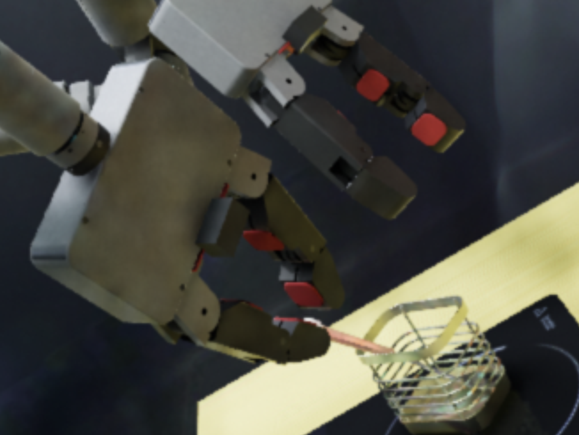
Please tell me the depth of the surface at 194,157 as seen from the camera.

About 34.9 inches.

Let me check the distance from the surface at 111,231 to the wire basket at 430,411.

About 15.6 inches.

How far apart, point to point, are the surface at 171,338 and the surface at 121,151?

About 6.5 inches.

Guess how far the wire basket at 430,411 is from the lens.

About 42.2 inches.

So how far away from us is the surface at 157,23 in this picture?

About 42.3 inches.

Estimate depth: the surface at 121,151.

About 32.7 inches.

